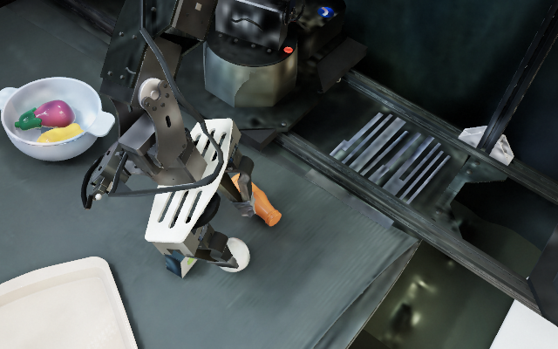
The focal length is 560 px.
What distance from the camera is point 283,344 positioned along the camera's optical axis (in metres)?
0.596

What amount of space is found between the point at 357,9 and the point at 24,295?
24.90 inches

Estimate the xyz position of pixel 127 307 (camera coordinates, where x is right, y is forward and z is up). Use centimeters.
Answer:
(-16.3, 60.5, -14.3)

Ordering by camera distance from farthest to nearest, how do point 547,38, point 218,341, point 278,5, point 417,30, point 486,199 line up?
point 486,199 > point 417,30 > point 278,5 > point 547,38 > point 218,341

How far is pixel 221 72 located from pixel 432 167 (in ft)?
1.033

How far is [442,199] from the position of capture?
2.416 feet

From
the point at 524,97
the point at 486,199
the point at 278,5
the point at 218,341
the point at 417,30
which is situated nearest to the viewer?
the point at 218,341

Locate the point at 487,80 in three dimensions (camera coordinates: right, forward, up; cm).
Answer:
(28.2, 75.9, 12.6)

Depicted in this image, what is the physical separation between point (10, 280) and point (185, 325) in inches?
7.55

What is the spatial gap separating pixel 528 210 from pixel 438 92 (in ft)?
0.748

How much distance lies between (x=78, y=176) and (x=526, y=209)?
2.131 ft

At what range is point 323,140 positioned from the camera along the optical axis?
2.585ft

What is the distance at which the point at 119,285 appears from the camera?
0.620 meters

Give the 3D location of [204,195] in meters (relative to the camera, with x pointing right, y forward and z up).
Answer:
(-0.069, 0.520, -0.019)

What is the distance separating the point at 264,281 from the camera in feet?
2.100

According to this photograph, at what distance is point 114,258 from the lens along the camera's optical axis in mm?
641

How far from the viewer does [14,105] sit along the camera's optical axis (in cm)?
71.8

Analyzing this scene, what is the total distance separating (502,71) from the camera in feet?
2.412

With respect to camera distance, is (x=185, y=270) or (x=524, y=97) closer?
(x=185, y=270)

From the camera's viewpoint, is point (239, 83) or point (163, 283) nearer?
point (163, 283)

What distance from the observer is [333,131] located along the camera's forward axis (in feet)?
2.625

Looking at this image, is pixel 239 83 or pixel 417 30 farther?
pixel 417 30

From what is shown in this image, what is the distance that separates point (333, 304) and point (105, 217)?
28.8 cm
